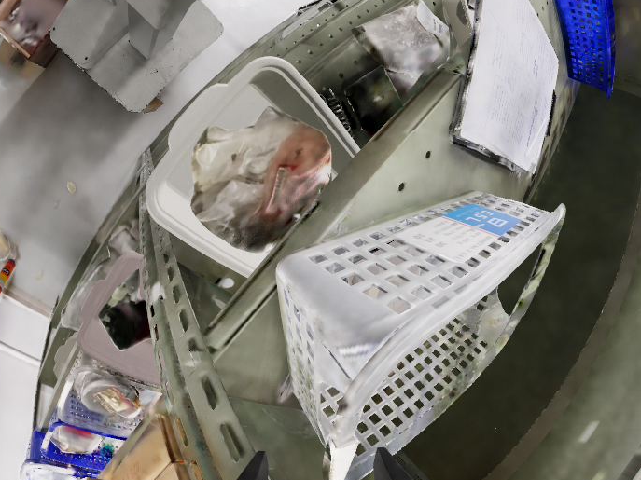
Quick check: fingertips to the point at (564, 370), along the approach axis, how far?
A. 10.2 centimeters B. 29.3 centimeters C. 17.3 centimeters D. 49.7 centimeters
C
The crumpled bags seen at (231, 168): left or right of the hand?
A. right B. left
B
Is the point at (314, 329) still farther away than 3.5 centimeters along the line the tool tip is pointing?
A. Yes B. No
A
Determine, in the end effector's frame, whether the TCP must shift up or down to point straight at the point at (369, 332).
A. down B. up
B
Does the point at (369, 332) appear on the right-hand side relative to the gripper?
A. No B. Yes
B
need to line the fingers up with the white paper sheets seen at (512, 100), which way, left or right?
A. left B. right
B
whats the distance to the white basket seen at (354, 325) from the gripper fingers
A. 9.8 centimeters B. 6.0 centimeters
B
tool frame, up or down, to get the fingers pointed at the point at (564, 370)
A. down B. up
A
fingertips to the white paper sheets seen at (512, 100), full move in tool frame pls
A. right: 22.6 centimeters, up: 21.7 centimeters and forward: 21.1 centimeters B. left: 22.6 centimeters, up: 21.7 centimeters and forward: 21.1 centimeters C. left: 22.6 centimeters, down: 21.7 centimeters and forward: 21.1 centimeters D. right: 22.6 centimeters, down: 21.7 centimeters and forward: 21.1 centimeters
A
